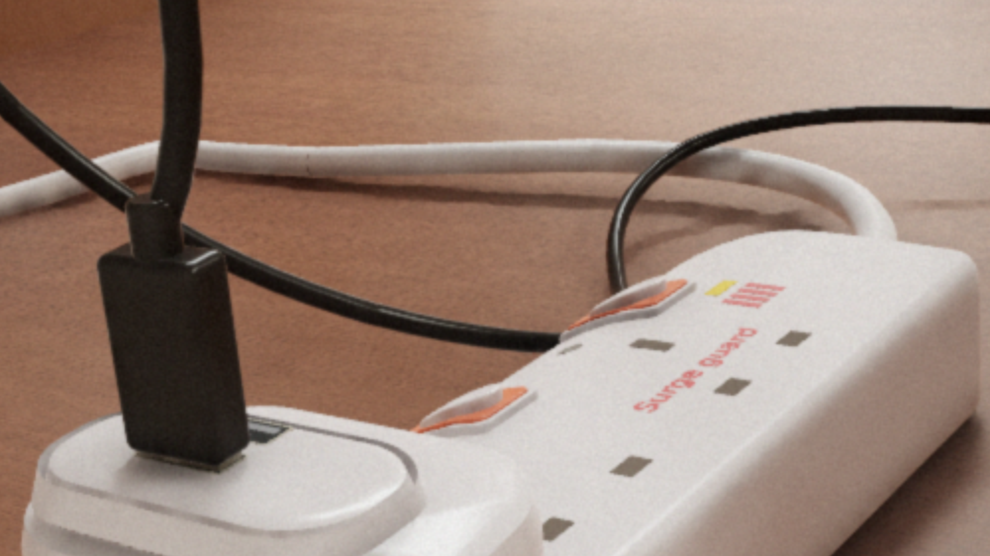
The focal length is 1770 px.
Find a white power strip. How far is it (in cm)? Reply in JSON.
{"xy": [638, 475], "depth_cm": 25.4}
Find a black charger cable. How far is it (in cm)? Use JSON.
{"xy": [175, 125], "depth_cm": 18.3}
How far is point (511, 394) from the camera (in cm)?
28.3
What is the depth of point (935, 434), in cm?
30.7
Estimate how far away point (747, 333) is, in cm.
29.7
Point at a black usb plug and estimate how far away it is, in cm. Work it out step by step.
Pixel: (147, 279)
Edge pixels: (152, 199), (189, 464)
Apparent span = sqrt((189 - 152)**2 + (464 - 199)**2) = 268 px
True span ~ 3.0 cm
Distance = focal length * true span / apparent span = 1770 * 3.0 / 268 = 19.8 cm
